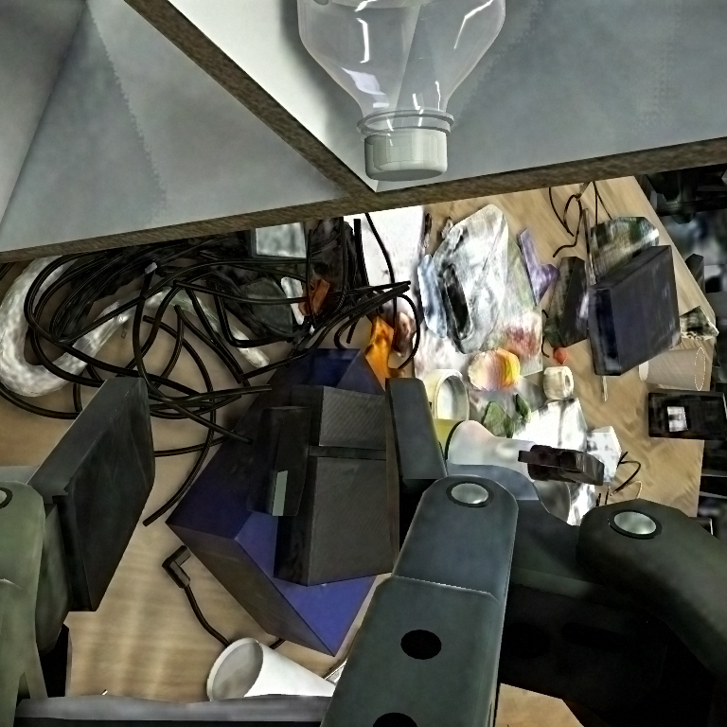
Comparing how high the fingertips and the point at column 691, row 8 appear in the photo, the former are lower.
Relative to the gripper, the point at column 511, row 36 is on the right.
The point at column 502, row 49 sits 18.4 cm from the gripper's fingertips.
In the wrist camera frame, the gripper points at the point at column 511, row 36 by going up.
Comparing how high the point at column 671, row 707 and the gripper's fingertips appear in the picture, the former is lower.
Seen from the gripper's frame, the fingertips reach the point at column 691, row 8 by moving 11.7 cm to the right, 7.8 cm up and 11.7 cm forward.
